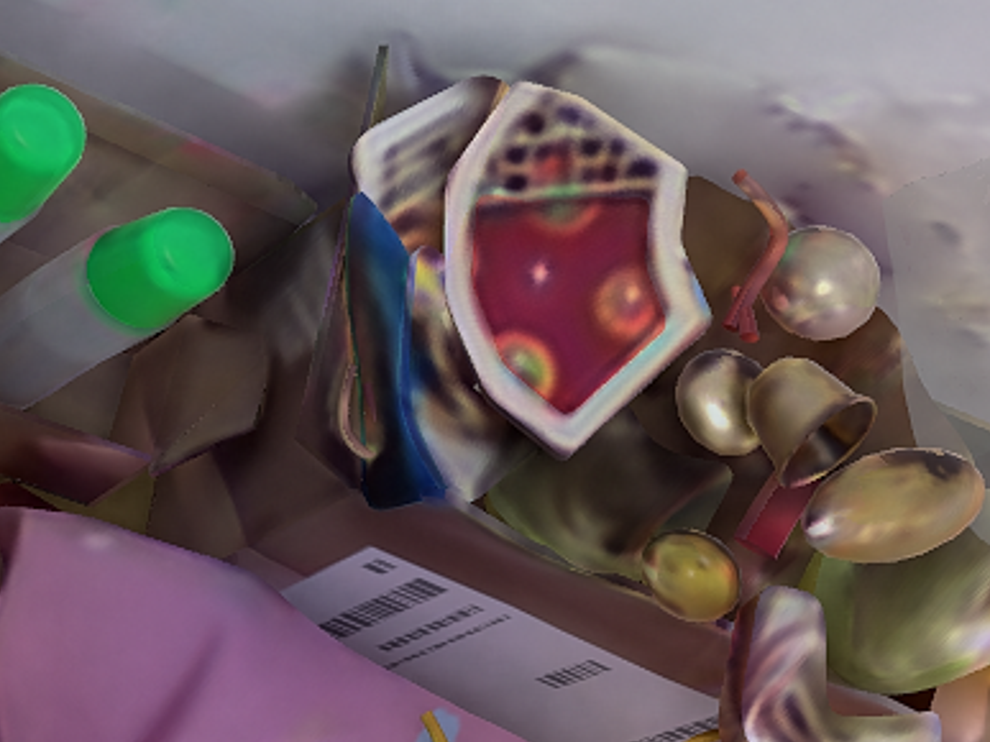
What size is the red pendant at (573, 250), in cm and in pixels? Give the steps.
Actual size ≈ 7.1 cm
Edge pixels: (473, 373), (657, 148)
Apparent size = √((657 − 473)² + (373 − 148)²) = 291 px
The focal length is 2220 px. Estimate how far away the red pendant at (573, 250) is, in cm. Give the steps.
Depth = focal length × actual size ÷ apparent size = 2220 × 7.1 ÷ 291 = 54.2 cm
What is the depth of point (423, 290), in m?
0.526
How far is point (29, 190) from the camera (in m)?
0.491
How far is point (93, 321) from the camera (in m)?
0.519
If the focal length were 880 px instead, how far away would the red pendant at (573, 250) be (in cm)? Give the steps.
Depth = focal length × actual size ÷ apparent size = 880 × 7.1 ÷ 291 = 21.5 cm
